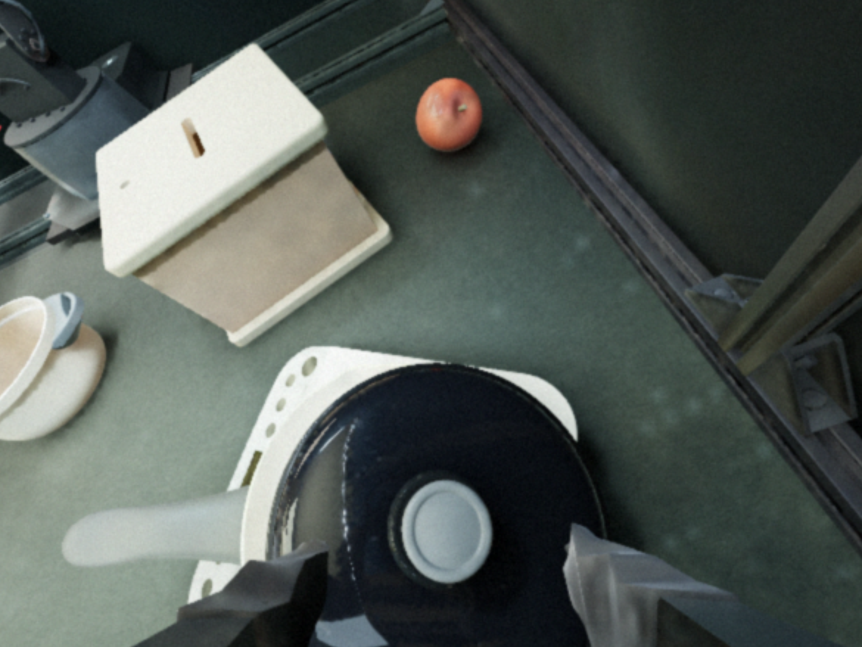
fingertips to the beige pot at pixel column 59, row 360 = 14 inches.
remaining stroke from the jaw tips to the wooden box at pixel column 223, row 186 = 6 inches.
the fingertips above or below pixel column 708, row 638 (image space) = Above.
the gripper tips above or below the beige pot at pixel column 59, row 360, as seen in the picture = Below.
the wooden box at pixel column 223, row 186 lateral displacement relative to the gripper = 4 inches left.
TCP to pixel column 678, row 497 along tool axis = 3 inches.
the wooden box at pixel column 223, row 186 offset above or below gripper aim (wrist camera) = 4 inches up.
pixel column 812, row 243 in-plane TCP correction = 4 inches right; 3 inches up.
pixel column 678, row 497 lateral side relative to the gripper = Right.
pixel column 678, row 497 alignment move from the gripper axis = 4 inches right; 2 inches down.
